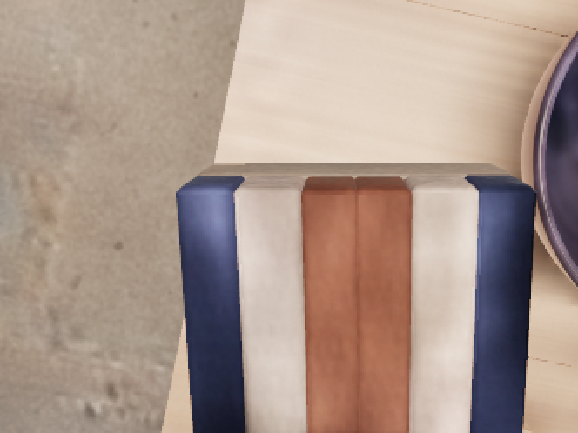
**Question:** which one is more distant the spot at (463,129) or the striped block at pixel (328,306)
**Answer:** spot at (463,129)

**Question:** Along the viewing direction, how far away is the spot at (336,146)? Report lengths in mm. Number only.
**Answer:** 308

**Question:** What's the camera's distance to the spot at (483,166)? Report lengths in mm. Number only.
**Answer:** 126

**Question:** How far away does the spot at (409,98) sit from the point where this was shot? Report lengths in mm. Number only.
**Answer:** 304

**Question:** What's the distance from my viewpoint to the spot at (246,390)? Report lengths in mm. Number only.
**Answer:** 111

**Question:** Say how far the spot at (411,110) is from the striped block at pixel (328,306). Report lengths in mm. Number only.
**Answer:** 213

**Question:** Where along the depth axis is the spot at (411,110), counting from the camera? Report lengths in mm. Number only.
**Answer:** 304

